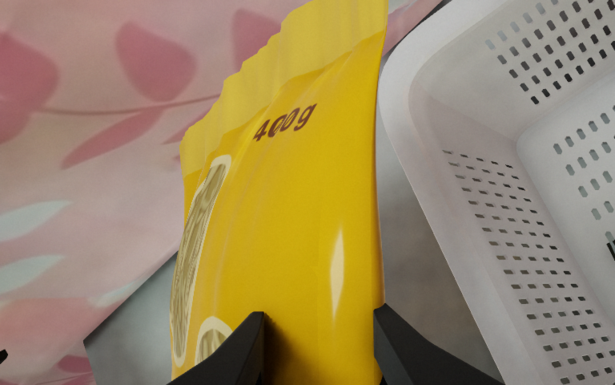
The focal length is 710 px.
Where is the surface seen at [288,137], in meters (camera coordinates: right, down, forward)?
(-0.005, -0.014, 0.176)

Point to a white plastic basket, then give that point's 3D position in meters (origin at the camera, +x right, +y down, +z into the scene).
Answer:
(457, 81), at (0.075, -0.055, 0.354)

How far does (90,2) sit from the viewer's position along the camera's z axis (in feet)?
0.987

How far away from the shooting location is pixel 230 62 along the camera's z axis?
369 mm

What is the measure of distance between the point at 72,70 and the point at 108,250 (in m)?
0.202

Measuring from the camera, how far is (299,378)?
0.156m

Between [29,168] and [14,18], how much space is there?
0.104 meters

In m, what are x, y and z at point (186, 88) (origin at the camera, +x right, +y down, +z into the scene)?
(-0.063, -0.054, 0.368)

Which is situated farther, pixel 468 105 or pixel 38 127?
pixel 468 105

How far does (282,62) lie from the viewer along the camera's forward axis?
0.679ft

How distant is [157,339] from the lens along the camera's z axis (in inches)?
21.92

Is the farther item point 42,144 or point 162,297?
point 162,297

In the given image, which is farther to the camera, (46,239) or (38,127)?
(46,239)

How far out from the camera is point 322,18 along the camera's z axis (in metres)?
0.192

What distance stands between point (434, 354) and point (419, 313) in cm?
31.3

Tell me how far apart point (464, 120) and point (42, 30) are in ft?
0.683

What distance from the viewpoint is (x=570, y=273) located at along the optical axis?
36.5 centimetres

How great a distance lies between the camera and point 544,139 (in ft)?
1.309
